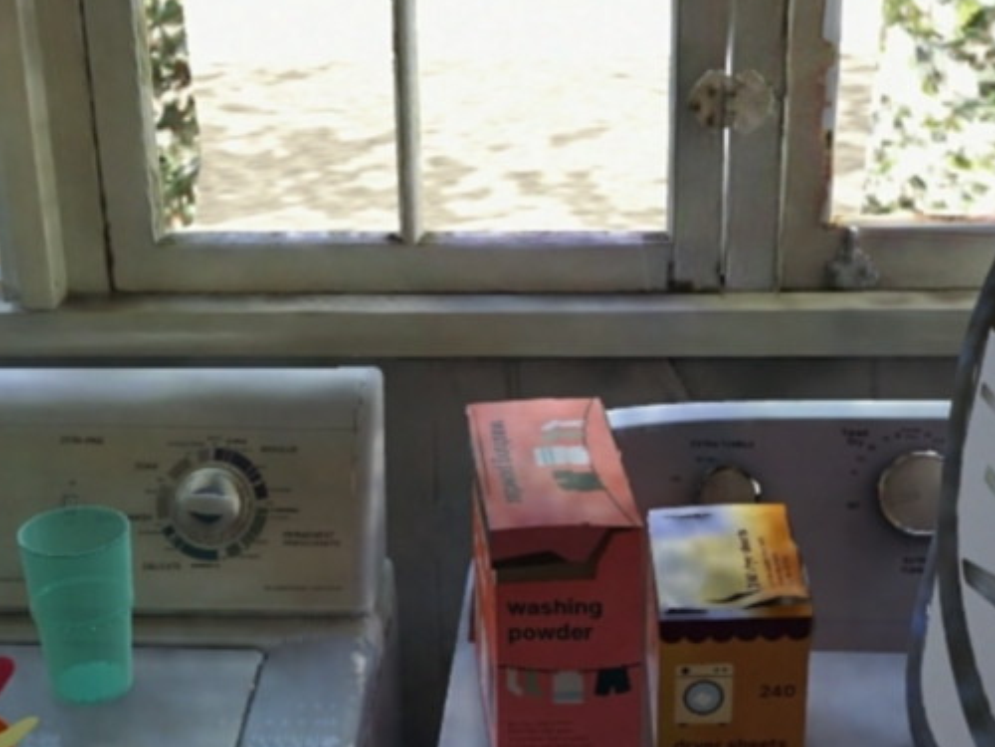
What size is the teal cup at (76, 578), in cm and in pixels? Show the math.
True span ≈ 15.9 cm
Endpoints: (71, 506), (87, 707)
Span in the image = sqrt((87 - 71)^2 + (707 - 506)^2) = 202 px
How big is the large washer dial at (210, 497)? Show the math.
True span ≈ 6.3 cm
Endpoints: (210, 468), (210, 543)
Span in the image = 543 - 468 = 75 px
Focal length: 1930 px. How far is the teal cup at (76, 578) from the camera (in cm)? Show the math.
Depth = focal length * true span / span in the image = 1930 * 15.9 / 202 = 151.9 cm
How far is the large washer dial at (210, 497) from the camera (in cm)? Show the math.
Depth = focal length * true span / span in the image = 1930 * 6.3 / 75 = 162.1 cm
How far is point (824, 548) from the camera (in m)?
1.551
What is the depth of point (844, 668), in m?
1.521
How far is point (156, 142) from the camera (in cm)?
182.1
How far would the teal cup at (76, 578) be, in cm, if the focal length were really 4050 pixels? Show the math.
Depth = focal length * true span / span in the image = 4050 * 15.9 / 202 = 318.8 cm
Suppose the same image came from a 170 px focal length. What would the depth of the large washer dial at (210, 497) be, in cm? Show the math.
Depth = focal length * true span / span in the image = 170 * 6.3 / 75 = 14.3 cm
